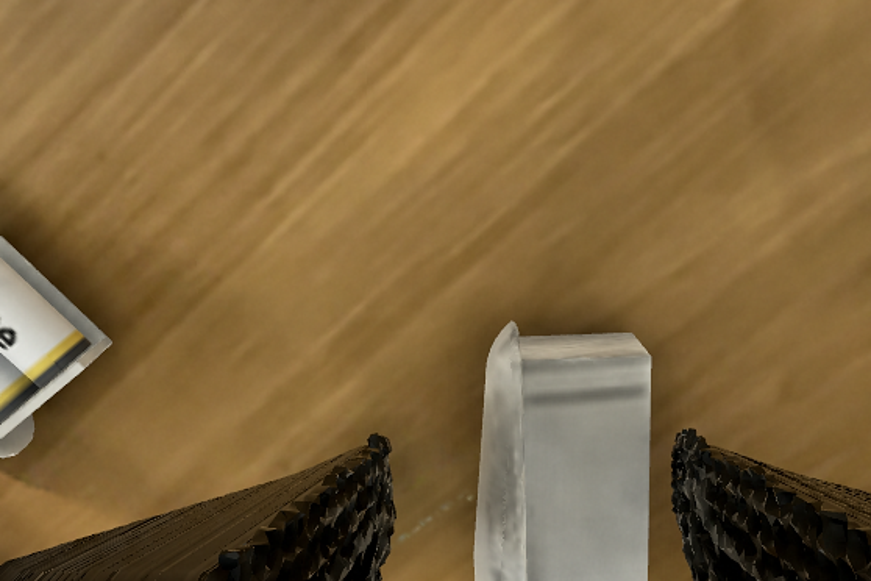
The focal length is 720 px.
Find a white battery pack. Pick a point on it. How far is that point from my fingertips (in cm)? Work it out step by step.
Where the fingertips would meet: pixel (534, 474), depth ~ 13.2 cm
White battery pack: pixel (589, 444), depth ~ 12.9 cm
Forward = object depth - fingertip depth = 12.9 - 13.2 = -0.3 cm
Right of the fingertips ~ 1.0 cm
Down from the fingertips ~ -0.7 cm
Straight-line distance = sqrt(forward**2 + right**2 + down**2) = sqrt((-0.3)**2 + 1.0**2 + (-0.7)**2) = 1.3 cm
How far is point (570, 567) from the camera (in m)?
0.132
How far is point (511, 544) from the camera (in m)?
0.126
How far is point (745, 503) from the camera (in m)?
0.099
